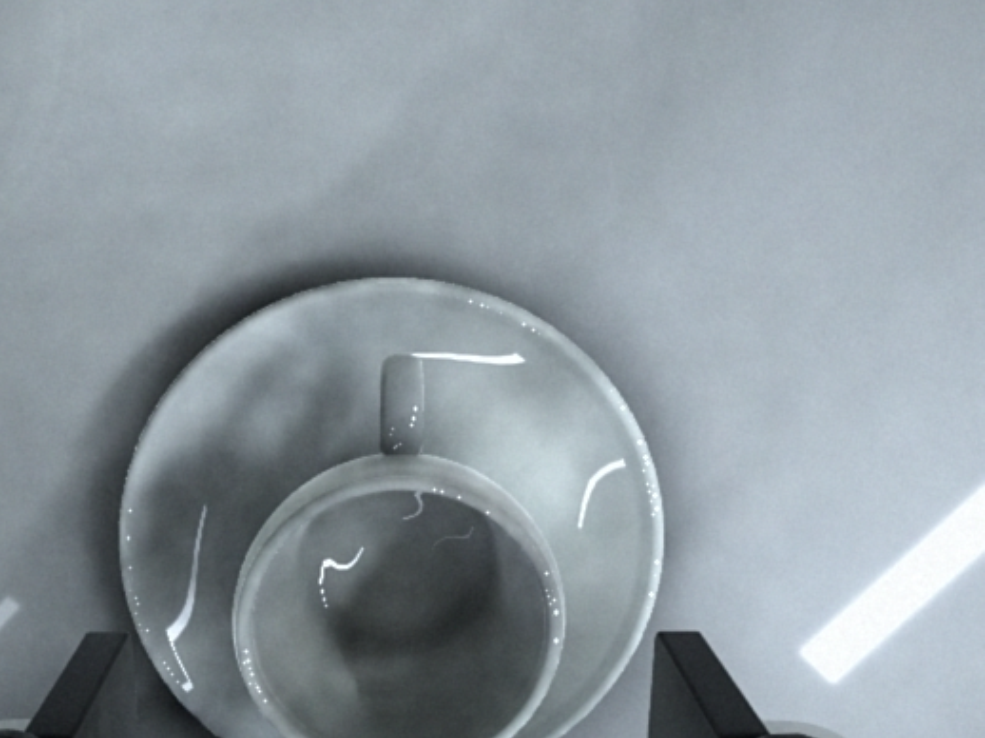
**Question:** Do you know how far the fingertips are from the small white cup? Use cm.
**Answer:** around 6.1cm

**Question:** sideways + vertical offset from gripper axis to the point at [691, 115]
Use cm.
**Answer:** 6.6cm to the right; 9.5cm up

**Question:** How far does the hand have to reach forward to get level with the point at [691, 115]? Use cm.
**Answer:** around 7.2cm

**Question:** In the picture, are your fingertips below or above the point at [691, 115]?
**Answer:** below

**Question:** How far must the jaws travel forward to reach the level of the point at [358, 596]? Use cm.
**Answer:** around 5.9cm

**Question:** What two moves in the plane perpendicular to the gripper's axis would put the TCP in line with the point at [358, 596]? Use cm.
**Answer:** 0.7cm to the left; 1.2cm down

